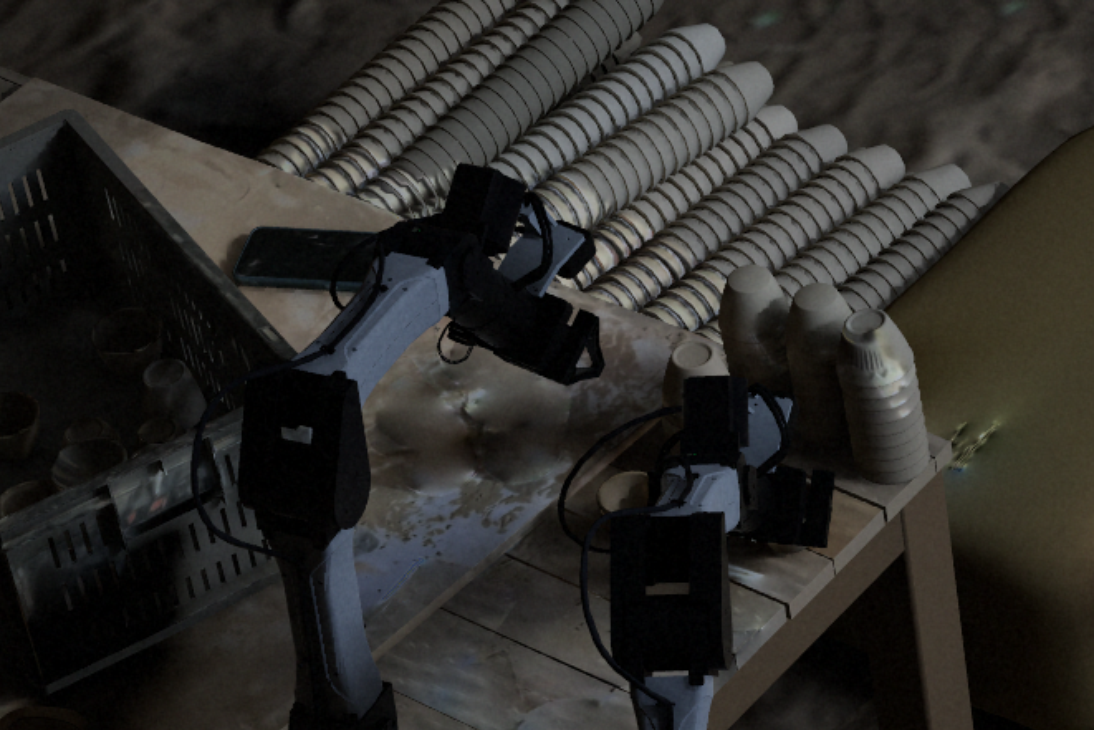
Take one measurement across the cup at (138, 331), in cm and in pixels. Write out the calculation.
Physical span: about 7.0 cm
Opposite edges: (106, 364), (156, 313)
Span in the image = sqrt((156 - 106)^2 + (364 - 313)^2) = 71 px
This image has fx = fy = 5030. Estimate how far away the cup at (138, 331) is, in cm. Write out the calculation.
Depth = focal length * physical span / span in the image = 5030 * 7.0 / 71 = 495.9 cm
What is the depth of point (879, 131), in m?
5.735
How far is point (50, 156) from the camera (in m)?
4.806
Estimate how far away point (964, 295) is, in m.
5.078
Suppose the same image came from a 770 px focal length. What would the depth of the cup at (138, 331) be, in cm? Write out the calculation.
Depth = focal length * physical span / span in the image = 770 * 7.0 / 71 = 75.9 cm
